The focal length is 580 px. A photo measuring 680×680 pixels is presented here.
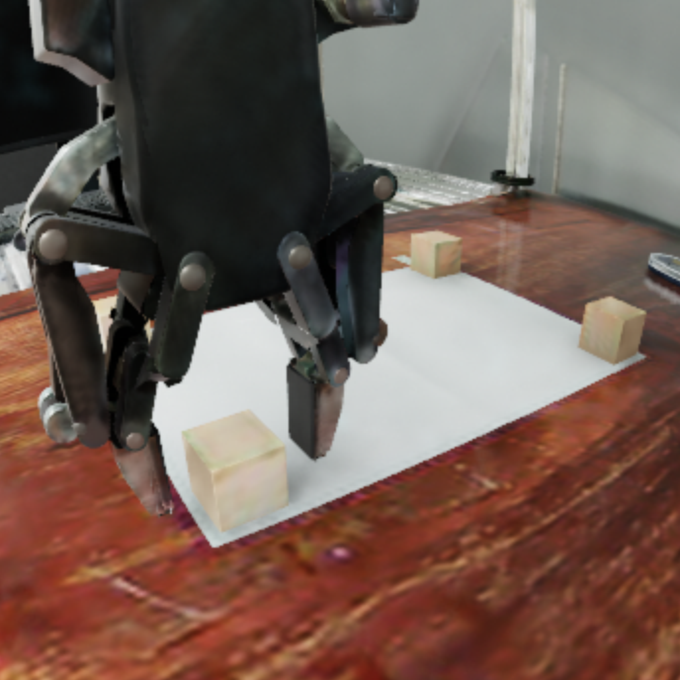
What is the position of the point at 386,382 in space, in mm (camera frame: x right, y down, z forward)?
(25, 22, 309)

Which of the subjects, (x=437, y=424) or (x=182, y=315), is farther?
(x=437, y=424)

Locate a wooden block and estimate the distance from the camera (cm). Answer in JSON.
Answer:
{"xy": [236, 471], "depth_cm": 19.8}

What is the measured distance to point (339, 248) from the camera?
0.638 feet

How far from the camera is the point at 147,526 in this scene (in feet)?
0.678

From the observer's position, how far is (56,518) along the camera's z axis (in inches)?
8.17

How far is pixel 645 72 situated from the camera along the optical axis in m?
0.647

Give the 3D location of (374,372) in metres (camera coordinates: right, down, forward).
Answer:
(0.019, 0.018, 0.319)

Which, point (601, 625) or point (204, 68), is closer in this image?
point (204, 68)

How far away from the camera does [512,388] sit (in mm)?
304

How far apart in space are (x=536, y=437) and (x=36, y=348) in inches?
12.29

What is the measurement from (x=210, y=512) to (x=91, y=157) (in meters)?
0.135

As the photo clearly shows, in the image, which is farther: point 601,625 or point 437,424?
point 437,424

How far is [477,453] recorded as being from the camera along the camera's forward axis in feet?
0.827

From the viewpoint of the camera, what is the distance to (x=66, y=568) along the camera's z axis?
0.184 metres

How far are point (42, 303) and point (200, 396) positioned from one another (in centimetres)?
16.2

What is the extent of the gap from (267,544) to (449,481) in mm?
81

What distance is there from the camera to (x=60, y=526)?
0.204 meters
